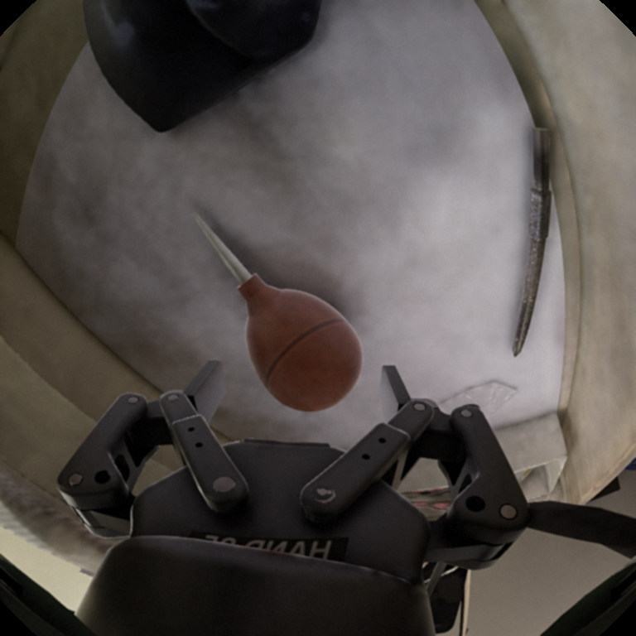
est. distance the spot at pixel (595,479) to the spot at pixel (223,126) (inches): 14.0
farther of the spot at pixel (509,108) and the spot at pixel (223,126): spot at pixel (223,126)
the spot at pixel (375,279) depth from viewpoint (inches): 6.3
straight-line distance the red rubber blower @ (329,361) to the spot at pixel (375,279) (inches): 2.1
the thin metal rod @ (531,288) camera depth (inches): 5.2
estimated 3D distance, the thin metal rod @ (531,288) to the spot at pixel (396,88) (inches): 4.9
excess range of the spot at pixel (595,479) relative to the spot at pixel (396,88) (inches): 1.8
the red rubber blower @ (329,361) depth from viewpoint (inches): 5.5
